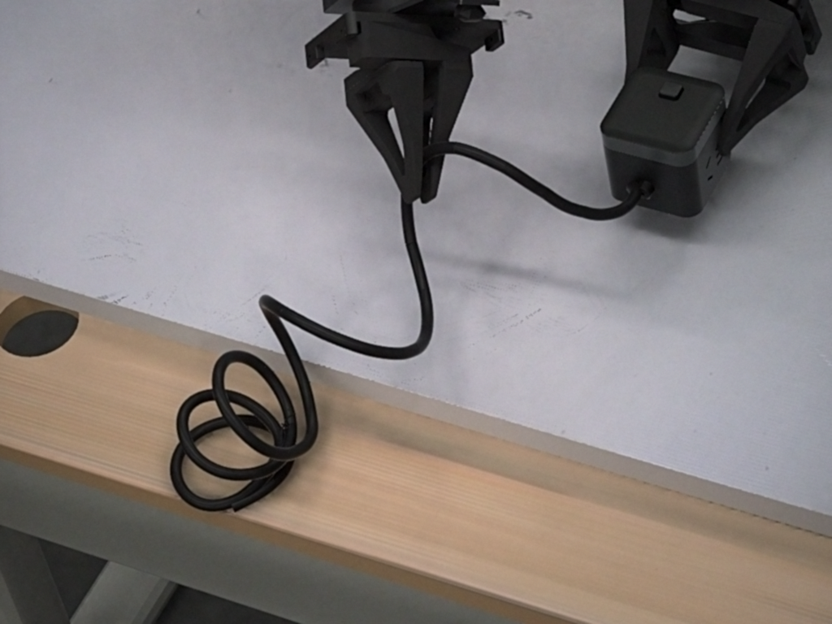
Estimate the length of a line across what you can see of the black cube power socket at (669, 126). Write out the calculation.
Actual span ≈ 8.2 cm
Edges: (649, 208), (682, 74)
Span in pixels = sqrt((682 - 649)^2 + (208 - 74)^2) = 138 px
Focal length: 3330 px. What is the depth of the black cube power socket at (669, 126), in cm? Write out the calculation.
Distance = focal length * actual span / span in pixels = 3330 * 8.2 / 138 = 197.9 cm
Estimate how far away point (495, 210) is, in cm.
202.4
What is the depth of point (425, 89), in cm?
192.9
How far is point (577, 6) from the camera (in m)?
2.13
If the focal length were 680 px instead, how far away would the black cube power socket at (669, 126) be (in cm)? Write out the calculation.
Distance = focal length * actual span / span in pixels = 680 * 8.2 / 138 = 40.4 cm
